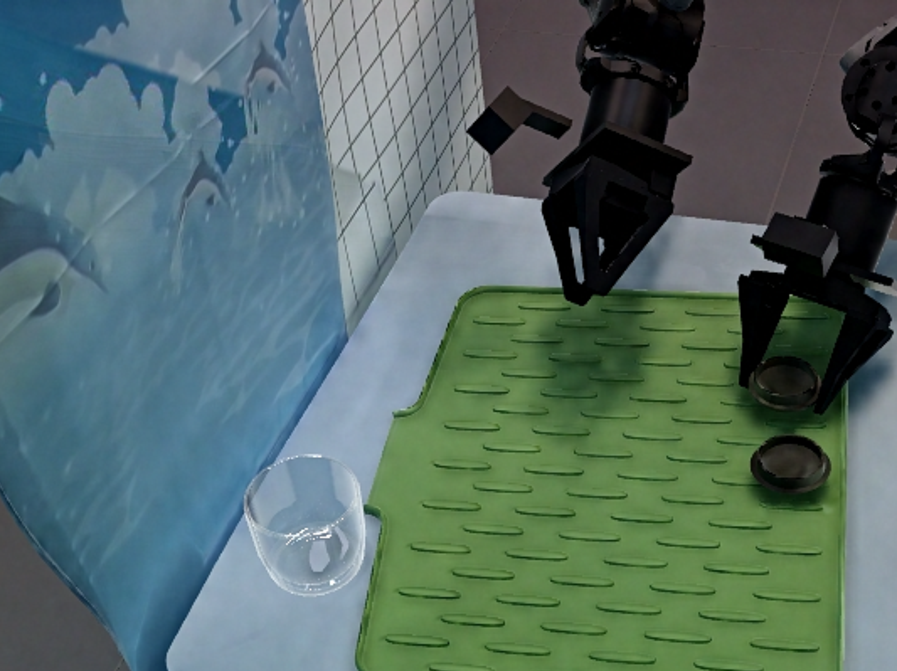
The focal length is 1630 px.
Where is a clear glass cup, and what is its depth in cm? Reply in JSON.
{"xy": [315, 490], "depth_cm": 110.1}
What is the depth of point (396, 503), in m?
1.132
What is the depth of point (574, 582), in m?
1.057
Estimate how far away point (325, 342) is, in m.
1.280
